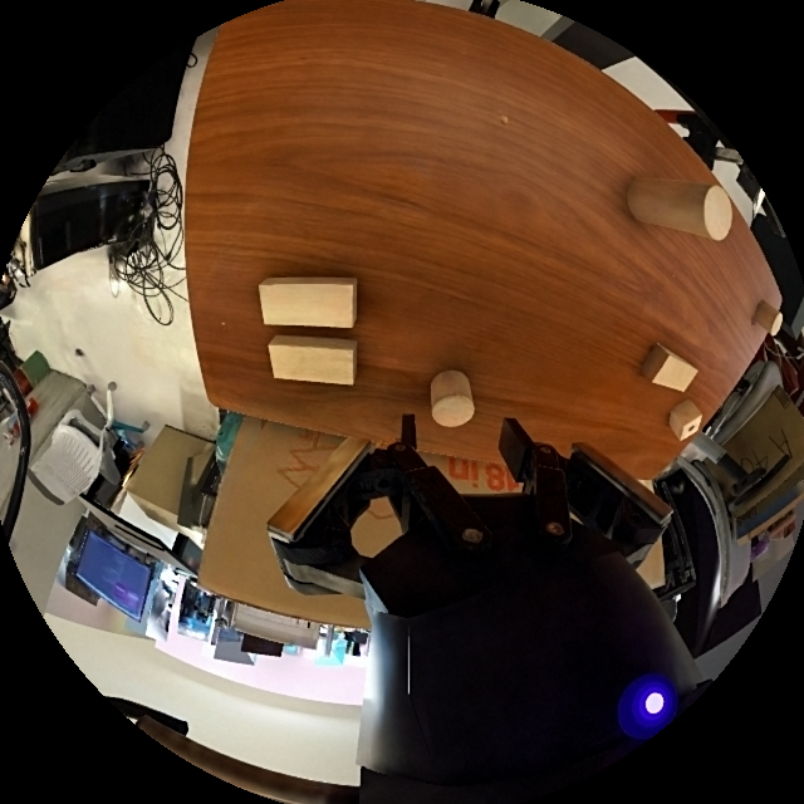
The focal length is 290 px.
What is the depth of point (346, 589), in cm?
7.0
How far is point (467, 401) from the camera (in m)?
0.187
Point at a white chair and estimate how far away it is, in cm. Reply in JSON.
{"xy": [94, 449], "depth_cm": 96.8}
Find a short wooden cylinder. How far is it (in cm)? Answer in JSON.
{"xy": [455, 392], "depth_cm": 18.6}
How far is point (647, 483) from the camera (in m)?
0.341
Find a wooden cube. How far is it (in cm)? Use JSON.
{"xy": [684, 426], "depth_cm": 20.0}
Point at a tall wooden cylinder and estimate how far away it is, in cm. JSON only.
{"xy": [651, 194], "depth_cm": 9.0}
